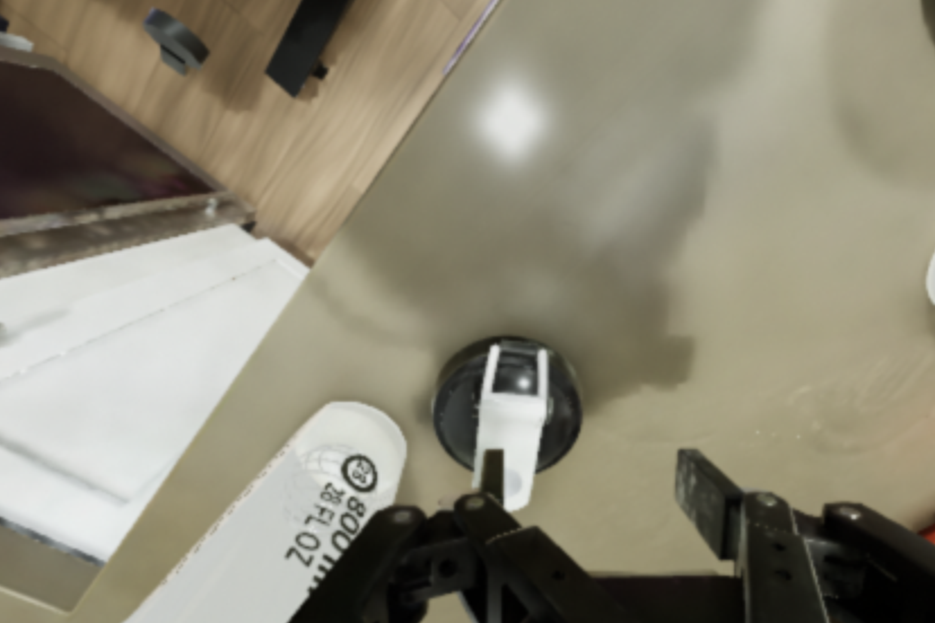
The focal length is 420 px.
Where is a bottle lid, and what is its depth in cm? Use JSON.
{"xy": [529, 416], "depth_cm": 22.2}
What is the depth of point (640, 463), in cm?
30.0
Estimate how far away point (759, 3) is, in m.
0.188
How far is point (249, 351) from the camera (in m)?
0.709
